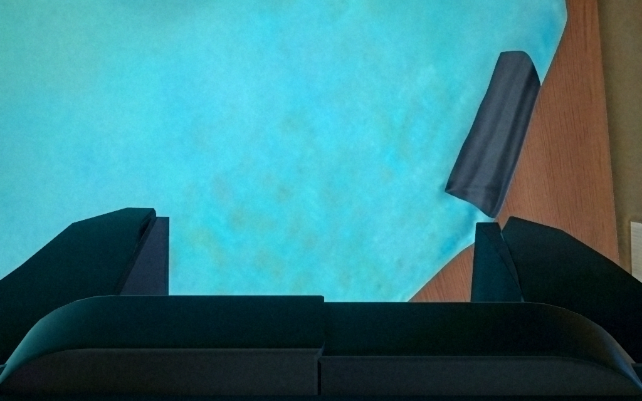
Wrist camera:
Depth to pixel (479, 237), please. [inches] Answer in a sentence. The camera is separated from pixel (479, 237) by 3.5 inches.
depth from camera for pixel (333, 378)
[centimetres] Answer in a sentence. The camera sees pixel (333, 378) at a depth of 2.3 centimetres.
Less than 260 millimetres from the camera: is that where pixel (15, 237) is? Yes
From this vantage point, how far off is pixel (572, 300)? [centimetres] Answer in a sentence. The range from the camera to pixel (572, 300) is 6.8 centimetres.
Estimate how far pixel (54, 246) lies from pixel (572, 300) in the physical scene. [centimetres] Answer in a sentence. As the crow flies, pixel (572, 300) to pixel (54, 246) is 5.9 centimetres.
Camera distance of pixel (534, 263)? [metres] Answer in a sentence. The distance from the camera to pixel (534, 263) is 0.075 metres.
